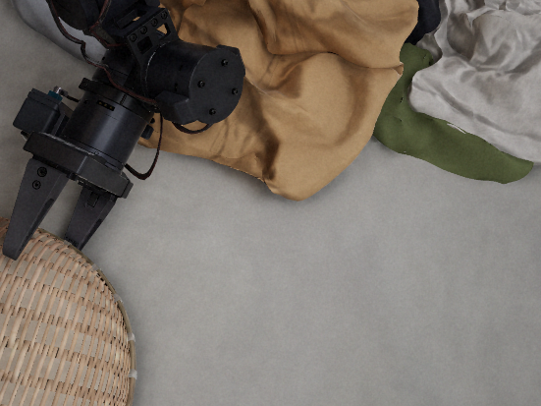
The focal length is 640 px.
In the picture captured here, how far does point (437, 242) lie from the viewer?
0.577 meters

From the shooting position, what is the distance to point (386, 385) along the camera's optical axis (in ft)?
1.723

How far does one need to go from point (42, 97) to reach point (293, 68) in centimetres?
22.5

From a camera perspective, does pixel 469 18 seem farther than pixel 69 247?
Yes

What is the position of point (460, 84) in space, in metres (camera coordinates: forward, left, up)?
(0.624, -0.188, 0.117)

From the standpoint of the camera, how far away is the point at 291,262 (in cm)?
57.2

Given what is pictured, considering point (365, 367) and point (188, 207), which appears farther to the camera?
point (188, 207)

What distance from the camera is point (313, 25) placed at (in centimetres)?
57.1

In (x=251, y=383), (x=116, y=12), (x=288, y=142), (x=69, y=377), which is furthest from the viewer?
(x=288, y=142)

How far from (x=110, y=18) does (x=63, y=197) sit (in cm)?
19.1

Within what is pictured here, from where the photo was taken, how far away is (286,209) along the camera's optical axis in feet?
1.947

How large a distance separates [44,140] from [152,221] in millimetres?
147

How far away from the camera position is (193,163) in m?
0.614

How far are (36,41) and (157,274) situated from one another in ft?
0.956

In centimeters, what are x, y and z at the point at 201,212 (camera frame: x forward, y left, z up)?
(59.4, 6.4, -0.9)

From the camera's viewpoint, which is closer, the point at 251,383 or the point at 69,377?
the point at 69,377

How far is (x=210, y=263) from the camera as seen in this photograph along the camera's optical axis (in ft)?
1.879

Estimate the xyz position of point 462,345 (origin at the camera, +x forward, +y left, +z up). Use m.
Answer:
(0.536, -0.162, -0.120)

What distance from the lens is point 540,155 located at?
59.8 centimetres

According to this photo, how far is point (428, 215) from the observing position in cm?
59.0

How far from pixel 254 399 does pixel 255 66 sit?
30.0 centimetres

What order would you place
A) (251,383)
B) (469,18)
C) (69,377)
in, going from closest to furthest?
(69,377) < (251,383) < (469,18)

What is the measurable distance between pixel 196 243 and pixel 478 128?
28.9cm
